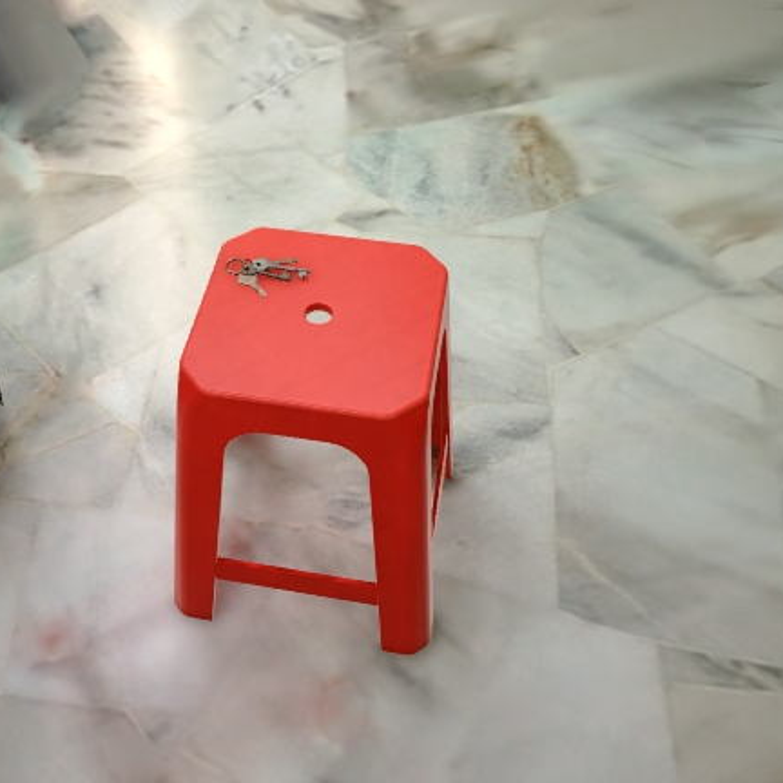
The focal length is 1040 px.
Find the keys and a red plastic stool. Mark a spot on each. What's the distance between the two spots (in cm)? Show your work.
Keys: pixel (241, 280), depth ≈ 121.8 cm
Red plastic stool: pixel (383, 359), depth ≈ 113.6 cm
Gap across the image ≈ 18.6 cm
Depth gap = 121.8 - 113.6 = 8.2 cm
Total distance = sqrt(gap across the image^2 + depth gap^2) = sqrt(18.6^2 + 8.2^2) = 20.3 cm
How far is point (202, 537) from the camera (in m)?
1.296
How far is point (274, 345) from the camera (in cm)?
115.3
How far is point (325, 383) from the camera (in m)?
1.115
